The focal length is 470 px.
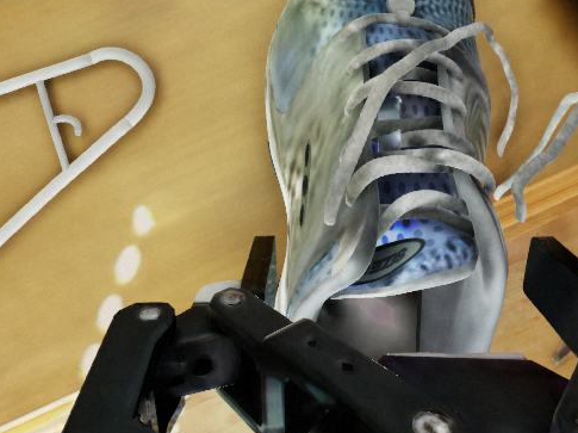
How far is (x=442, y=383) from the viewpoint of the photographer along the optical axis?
9.1 cm

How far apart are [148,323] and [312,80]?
124 millimetres

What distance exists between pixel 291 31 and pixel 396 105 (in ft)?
0.205

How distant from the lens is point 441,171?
15.3 cm

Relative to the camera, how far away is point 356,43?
183mm

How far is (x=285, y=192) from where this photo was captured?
22.4 cm

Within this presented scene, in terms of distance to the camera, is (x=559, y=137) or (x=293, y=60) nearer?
(x=559, y=137)

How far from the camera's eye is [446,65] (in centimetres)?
17.0

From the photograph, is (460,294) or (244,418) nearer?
(244,418)

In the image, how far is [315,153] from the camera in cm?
18.6

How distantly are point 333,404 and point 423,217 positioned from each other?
8.4cm

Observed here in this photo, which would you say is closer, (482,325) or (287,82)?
(482,325)

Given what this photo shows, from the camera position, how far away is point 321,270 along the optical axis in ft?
0.526

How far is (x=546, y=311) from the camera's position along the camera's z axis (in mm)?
144

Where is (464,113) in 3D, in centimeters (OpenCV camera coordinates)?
(6.2, -3.6, 16.2)

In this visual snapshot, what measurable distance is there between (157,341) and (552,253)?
11.6cm

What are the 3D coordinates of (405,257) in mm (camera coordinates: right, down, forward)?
(37, 13, 146)
